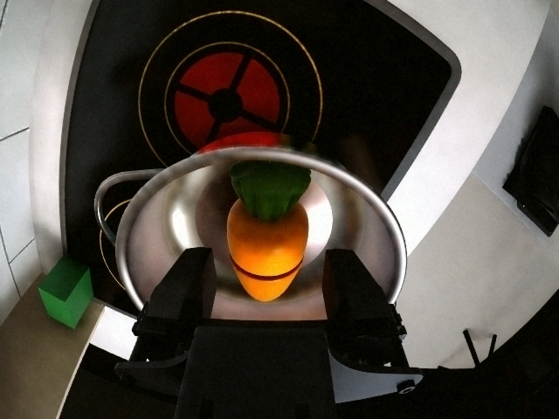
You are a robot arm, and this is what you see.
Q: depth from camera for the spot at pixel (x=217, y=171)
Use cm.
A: 13.2 centimeters.
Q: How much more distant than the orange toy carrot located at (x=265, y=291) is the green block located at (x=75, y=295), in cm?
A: 2.4 centimeters.
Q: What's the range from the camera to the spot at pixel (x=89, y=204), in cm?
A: 14.1 centimeters.
